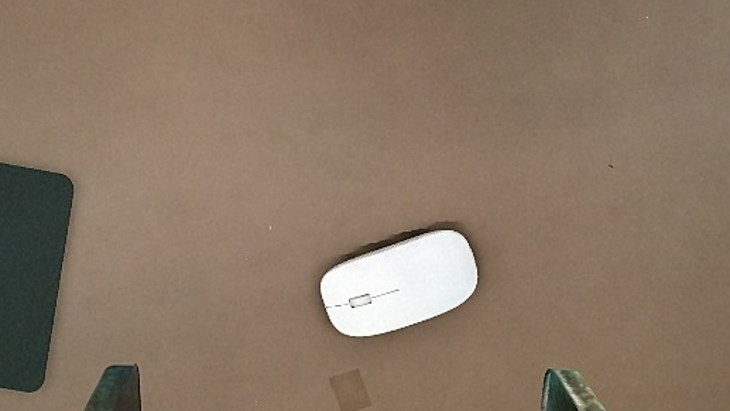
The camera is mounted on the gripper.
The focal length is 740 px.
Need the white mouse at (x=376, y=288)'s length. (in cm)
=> About 11.2 centimeters.
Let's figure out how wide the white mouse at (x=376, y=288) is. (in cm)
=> About 5.8 centimeters.
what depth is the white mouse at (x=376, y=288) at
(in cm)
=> About 51.6 centimeters.
